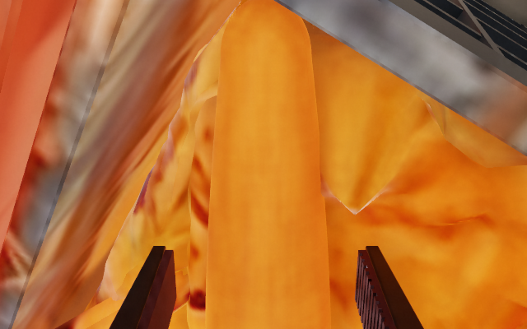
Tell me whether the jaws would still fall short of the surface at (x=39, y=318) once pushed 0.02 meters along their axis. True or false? True
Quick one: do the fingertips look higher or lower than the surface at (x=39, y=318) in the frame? Higher
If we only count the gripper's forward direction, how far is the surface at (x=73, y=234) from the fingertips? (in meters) 0.025 meters
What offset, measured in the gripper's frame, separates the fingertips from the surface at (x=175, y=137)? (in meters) Left 0.037 meters; up 0.043 meters; forward 0.028 meters
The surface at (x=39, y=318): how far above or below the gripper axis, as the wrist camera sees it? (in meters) Down 0.056 meters
